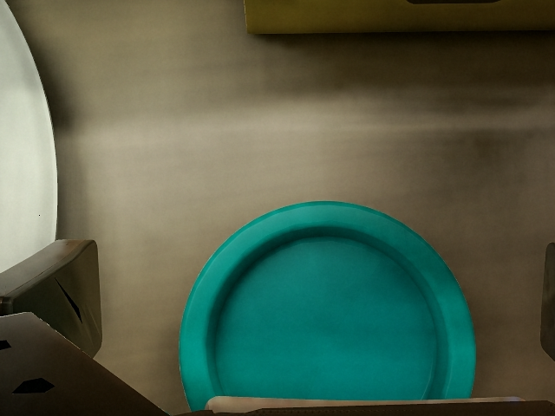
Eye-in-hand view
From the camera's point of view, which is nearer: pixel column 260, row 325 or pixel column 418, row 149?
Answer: Looks like pixel column 260, row 325.
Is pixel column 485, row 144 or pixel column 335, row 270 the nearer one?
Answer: Pixel column 335, row 270 is closer.
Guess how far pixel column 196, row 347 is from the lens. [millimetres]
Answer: The depth is 107 millimetres.
